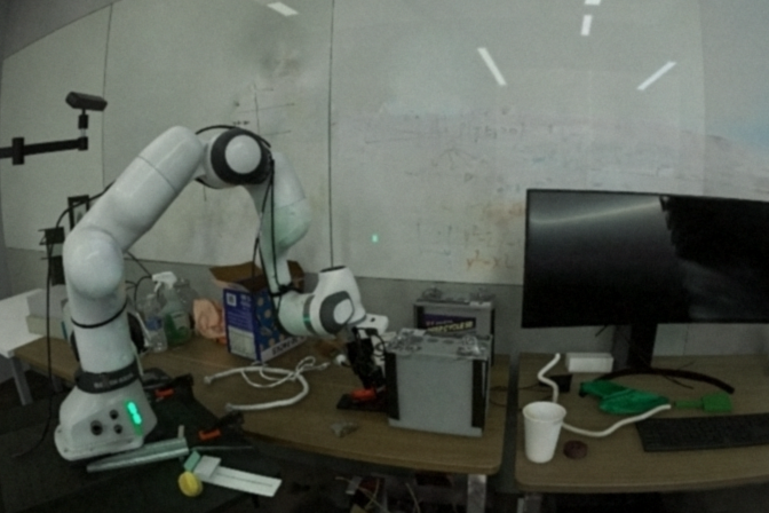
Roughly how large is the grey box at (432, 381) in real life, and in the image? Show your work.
Actual size ≈ 23.5 cm
Opposite edges: (384, 378), (489, 386)
Size in the image = √((489 - 384)² + (386 - 378)²) = 105 px
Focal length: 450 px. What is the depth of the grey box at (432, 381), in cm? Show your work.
Depth = focal length · actual size / size in the image = 450 · 23.5 / 105 = 100.7 cm
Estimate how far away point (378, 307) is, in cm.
152.4
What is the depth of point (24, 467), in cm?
50.2
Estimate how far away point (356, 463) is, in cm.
166.8
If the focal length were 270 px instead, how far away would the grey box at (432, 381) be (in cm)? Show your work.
Depth = focal length · actual size / size in the image = 270 · 23.5 / 105 = 60.4 cm
